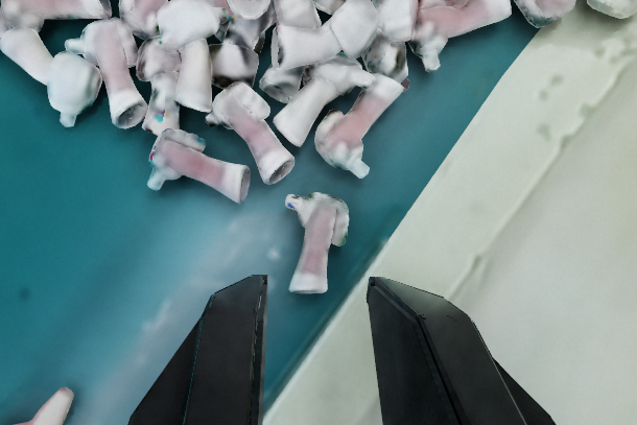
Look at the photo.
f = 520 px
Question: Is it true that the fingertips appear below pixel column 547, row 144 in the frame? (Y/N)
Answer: Y.

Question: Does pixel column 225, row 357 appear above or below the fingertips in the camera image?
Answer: In the camera image, pixel column 225, row 357 is below the fingertips.

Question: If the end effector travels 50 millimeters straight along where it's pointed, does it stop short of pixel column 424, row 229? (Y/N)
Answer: N.

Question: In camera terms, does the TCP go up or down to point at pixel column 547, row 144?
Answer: Go up.

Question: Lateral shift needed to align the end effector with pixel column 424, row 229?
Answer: Around 27 millimeters to the right.

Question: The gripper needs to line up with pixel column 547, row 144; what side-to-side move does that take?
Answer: I'd say 55 millimeters to the right.

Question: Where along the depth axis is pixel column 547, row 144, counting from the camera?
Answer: Approximately 121 millimeters.

